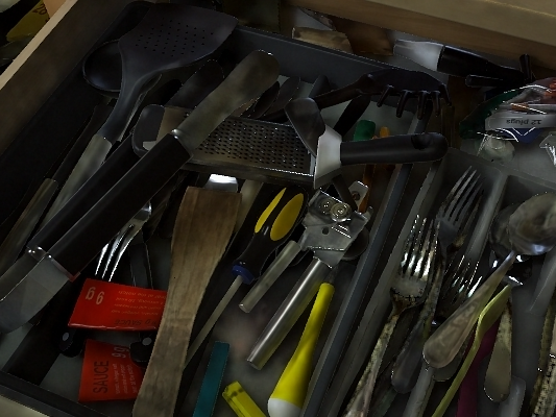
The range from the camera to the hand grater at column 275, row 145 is 571 mm.
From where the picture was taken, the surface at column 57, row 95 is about 619 mm away.
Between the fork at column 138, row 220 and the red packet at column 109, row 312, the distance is 77 mm.
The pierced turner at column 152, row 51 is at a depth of 617 mm.
